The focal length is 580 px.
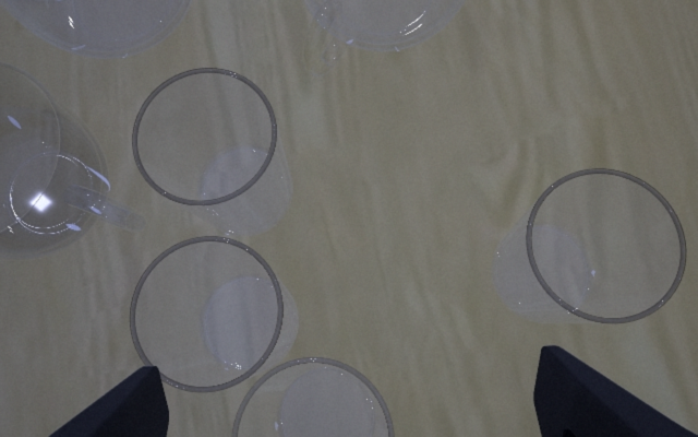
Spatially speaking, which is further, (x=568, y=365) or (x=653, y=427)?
(x=568, y=365)

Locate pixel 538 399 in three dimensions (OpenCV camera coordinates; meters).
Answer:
(0.036, 0.035, 0.110)

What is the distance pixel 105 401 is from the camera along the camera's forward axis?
0.307ft

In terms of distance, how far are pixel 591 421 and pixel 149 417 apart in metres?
0.075

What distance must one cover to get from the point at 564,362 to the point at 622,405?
1.7 cm

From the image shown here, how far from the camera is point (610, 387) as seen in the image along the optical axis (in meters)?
0.087

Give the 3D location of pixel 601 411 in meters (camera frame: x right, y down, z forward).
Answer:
(0.036, 0.028, 0.083)

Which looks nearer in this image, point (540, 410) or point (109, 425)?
point (109, 425)

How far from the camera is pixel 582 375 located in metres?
0.092

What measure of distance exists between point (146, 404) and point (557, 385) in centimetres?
7.2

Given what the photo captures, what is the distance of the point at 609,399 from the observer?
84mm

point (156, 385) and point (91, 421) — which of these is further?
point (156, 385)

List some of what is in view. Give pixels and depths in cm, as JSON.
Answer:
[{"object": "clear glass", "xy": [629, 262], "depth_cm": 23.3}]

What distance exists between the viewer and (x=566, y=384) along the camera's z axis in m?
0.095

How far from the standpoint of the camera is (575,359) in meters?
0.099

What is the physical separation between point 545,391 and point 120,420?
74 mm

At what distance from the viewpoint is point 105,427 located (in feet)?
0.285

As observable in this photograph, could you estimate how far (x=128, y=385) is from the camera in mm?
100
